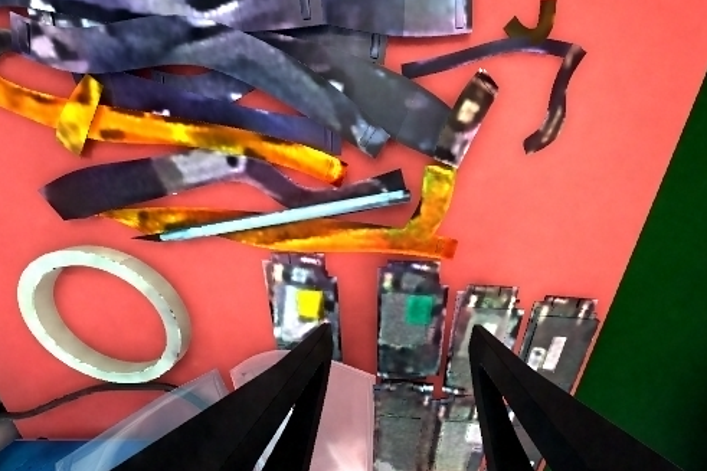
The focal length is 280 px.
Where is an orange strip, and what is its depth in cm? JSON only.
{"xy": [81, 118], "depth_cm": 14.5}
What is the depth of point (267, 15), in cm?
12.9
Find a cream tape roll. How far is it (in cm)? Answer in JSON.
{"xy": [39, 317], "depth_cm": 18.7}
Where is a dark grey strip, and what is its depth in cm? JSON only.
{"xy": [81, 202], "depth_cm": 16.5}
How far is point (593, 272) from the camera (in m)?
0.182
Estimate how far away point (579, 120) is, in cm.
15.0
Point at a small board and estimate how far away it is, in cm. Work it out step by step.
Location: (405, 356)
Edges: (377, 318), (444, 320)
Size in the image = √((444 - 377)² + (320 - 318)²) = 67 px
Real size ≈ 4.6 cm
Depth = focal length · real size / size in the image = 280 · 4.6 / 67 = 19.2 cm
